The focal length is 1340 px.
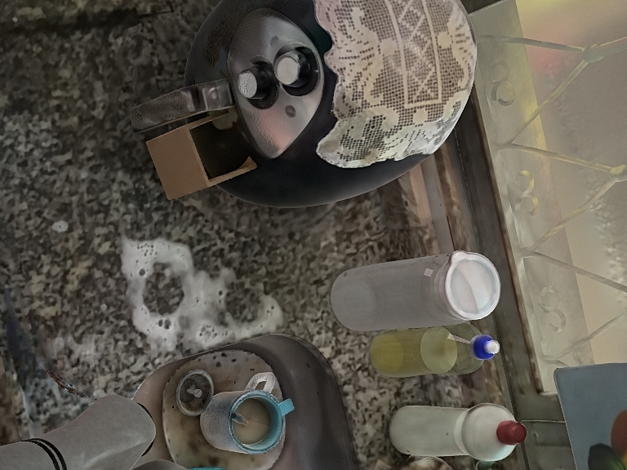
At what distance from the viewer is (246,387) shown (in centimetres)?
183.3

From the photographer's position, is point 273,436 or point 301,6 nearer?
point 301,6

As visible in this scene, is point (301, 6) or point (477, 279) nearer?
point (301, 6)

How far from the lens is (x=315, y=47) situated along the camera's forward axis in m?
1.457

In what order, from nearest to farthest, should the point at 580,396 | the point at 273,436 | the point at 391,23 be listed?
the point at 391,23 → the point at 580,396 → the point at 273,436

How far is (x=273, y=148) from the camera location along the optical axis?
153.7 cm

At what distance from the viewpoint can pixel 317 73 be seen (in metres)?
1.457

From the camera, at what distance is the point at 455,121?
153.8 centimetres

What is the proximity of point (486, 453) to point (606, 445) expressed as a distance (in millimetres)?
152

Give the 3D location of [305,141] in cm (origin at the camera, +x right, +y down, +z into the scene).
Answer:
(-0.9, -10.5, 150.3)

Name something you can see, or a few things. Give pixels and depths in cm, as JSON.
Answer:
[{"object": "black air fryer", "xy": [262, 121], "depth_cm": 152.3}, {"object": "white bottle", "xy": [435, 427], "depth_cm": 171.9}, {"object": "white lace doily", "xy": [429, 82], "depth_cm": 147.6}, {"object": "mug", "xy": [219, 408], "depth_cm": 178.2}, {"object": "drain strainer", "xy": [192, 403], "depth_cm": 182.0}, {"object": "clear jug", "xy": [406, 293], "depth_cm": 161.4}]

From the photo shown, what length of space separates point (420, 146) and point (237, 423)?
494mm

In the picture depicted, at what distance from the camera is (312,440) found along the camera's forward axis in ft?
6.128

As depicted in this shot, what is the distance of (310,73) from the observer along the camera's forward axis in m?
1.460

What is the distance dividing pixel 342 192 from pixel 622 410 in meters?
0.408

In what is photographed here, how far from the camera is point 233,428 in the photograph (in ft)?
5.845

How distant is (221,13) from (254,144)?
16.7 cm

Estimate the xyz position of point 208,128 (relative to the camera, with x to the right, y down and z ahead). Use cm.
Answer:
(-12.6, -12.7, 160.7)
